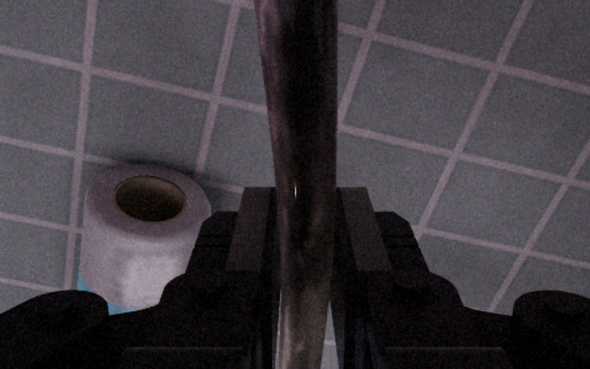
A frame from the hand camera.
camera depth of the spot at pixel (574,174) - 0.28 m
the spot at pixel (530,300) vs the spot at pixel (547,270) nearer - The spot at pixel (530,300)
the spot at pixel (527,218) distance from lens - 0.29 m
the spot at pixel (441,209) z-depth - 0.29 m
